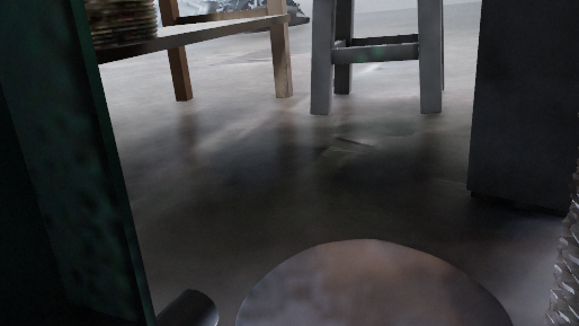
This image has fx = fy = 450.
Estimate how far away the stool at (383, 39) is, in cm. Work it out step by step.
Actual span ≈ 28.5 cm
Opposite edges: (312, 39), (443, 39)
Span in pixels = 443 - 312 = 131 px
Distance = focal length · actual span / span in pixels = 450 · 28.5 / 131 = 97.9 cm
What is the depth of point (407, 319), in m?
0.39
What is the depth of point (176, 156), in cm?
91.8
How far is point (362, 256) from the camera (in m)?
0.48
